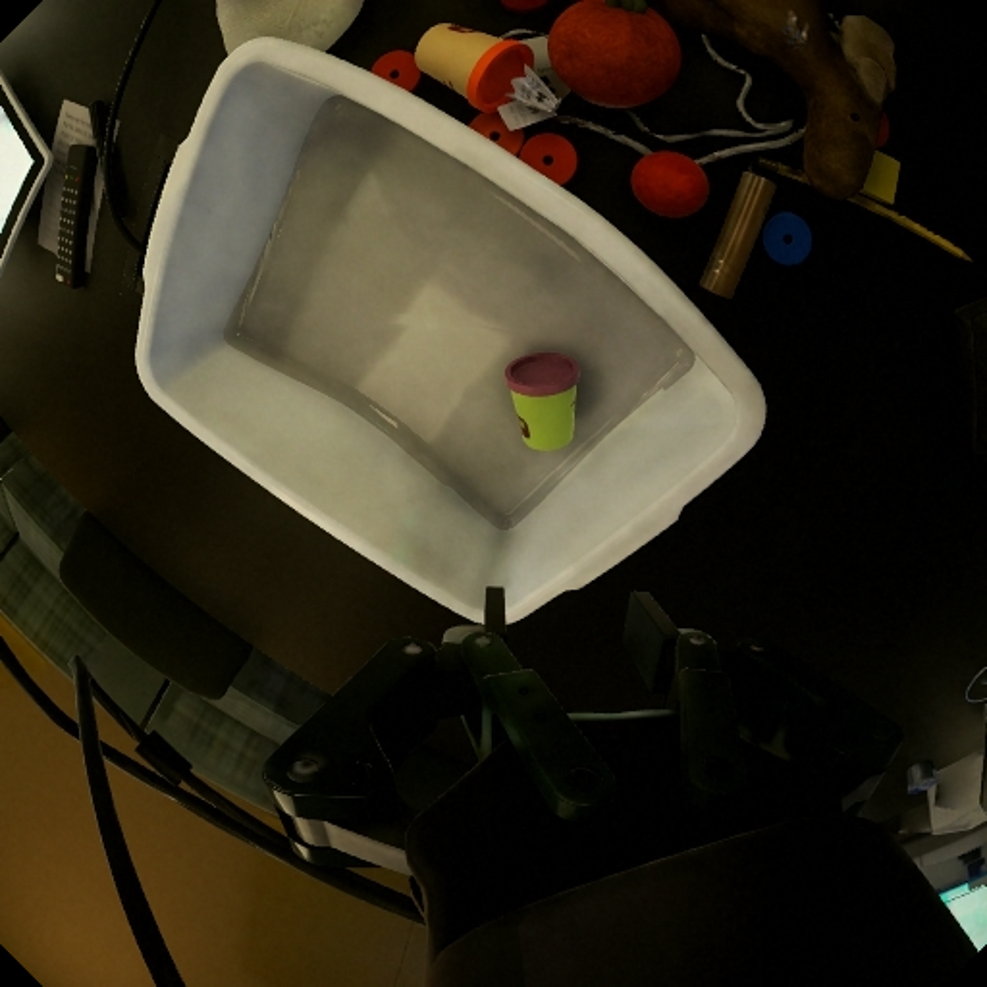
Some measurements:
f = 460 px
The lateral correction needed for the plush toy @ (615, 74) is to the right.
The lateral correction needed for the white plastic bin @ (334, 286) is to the left.
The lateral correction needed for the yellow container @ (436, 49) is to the left.
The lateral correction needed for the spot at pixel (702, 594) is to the right.
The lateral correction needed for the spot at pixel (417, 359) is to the left.
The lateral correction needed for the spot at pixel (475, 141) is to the left.
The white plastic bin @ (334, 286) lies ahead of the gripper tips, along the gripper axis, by eighteen centimetres.
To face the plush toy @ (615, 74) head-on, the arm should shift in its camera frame up.
